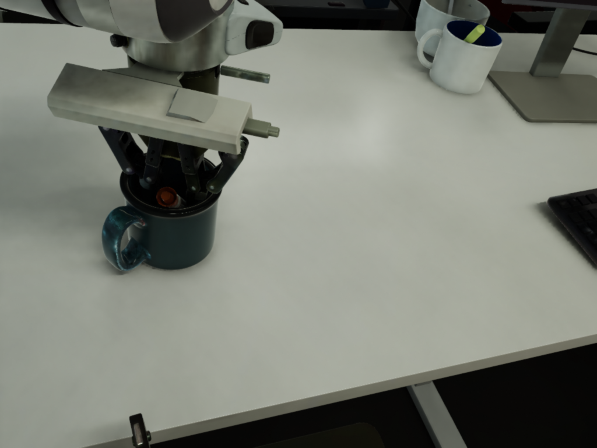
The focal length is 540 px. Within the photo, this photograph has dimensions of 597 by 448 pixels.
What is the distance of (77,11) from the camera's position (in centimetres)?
29.3

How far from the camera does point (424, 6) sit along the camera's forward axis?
1026 mm

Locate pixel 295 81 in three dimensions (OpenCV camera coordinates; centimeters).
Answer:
(-0.5, -24.4, 91.8)

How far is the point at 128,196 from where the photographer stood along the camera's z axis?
523 millimetres

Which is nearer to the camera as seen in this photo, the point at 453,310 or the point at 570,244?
the point at 453,310

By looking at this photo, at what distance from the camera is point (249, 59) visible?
3.109ft

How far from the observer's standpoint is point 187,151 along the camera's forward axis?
0.49m

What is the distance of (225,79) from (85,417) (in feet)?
1.94

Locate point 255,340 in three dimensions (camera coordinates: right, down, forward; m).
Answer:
(-0.043, 0.117, 0.539)

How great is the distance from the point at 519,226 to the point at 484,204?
0.06m

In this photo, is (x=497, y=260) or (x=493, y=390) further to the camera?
(x=493, y=390)

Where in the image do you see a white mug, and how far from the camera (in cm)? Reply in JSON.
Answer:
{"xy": [452, 64], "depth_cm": 95.1}

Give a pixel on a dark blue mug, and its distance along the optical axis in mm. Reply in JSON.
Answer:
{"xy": [185, 242], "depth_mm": 555}

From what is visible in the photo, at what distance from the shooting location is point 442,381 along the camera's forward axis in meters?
1.52

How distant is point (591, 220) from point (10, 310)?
0.72m

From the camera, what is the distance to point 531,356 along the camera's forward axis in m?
0.61

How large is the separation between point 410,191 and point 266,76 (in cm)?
37.0

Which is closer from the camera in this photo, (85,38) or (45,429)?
(45,429)

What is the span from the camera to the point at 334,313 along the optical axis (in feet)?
1.90
